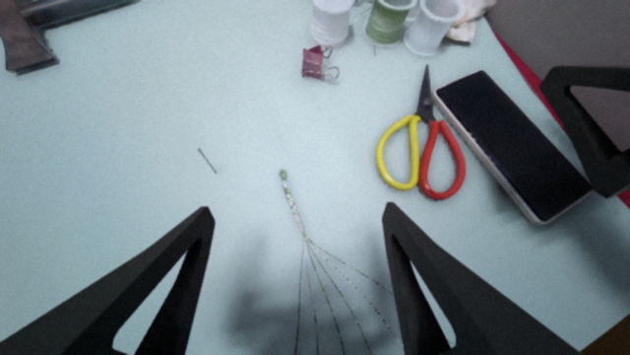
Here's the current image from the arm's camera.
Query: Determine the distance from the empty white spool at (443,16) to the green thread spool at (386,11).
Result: Approx. 7.7cm.
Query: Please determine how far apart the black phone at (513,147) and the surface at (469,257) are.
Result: Approx. 12.4cm.
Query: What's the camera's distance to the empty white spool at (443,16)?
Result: Approx. 26.8cm.
